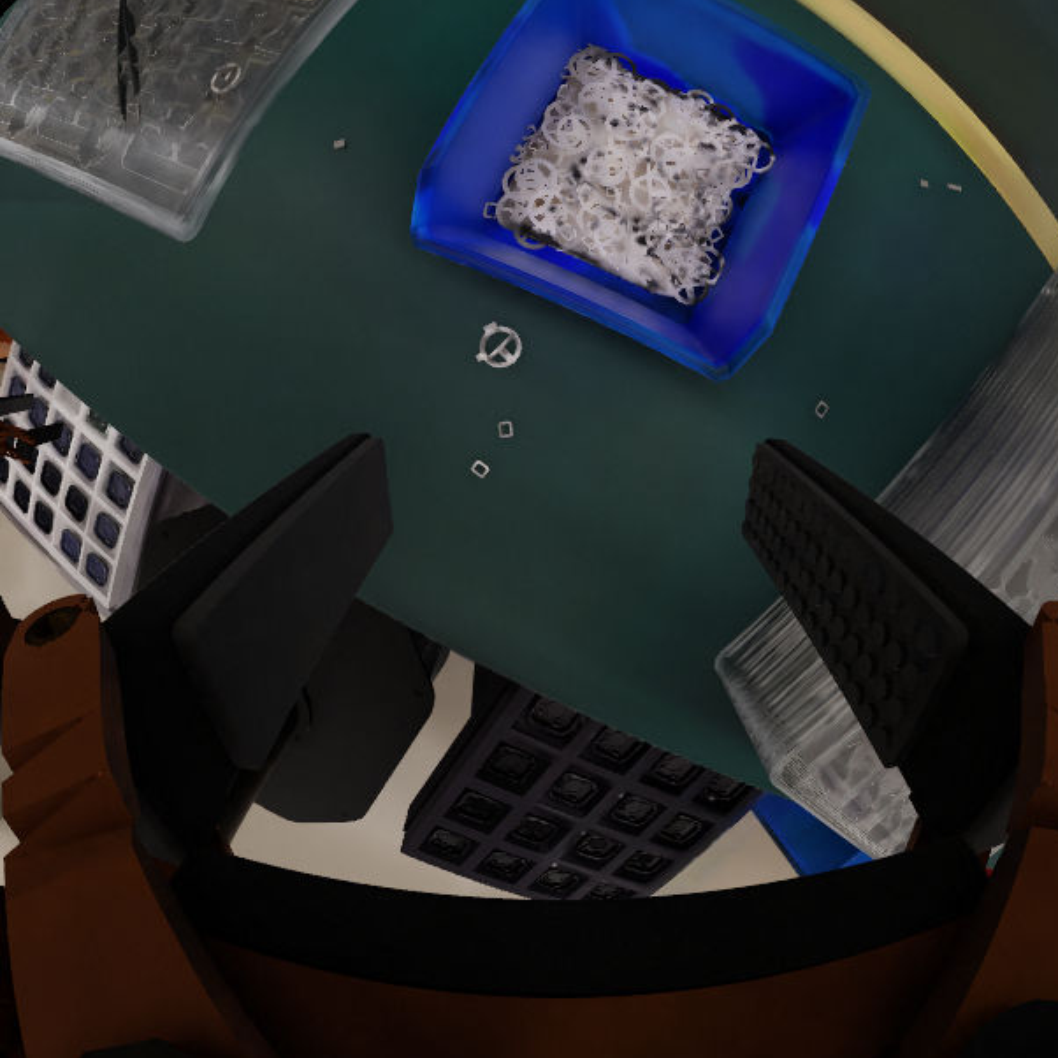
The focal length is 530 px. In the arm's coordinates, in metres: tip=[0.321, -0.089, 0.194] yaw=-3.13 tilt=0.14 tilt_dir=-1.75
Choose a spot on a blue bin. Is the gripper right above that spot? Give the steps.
Blue bin: at (775, 222)
Where the gripper would land: (556, 419)
Offset right in the image ≈ 0.075 m
Offset up in the image ≈ 0.078 m
Image right, in the arm's axes = (cos(yaw), sin(yaw)) = (cos(-3.13), sin(-3.13)) = (-1.000, -0.012)
Image up, in the arm's axes = (-sin(yaw), cos(yaw)) = (0.012, -1.000)
Move = offset right · image right + offset up · image up = 0.075 · (-1.000, -0.012) + 0.078 · (0.012, -1.000) = (-0.074, -0.079) m
Target = tip + move = (0.321, -0.089) + (-0.074, -0.079) = (0.247, -0.168) m
Length of the move = √((-0.074)² + (-0.079)²) = 0.108 m
Lined up (within 0.02 m)? 0.108 ≥ 0.02, so no
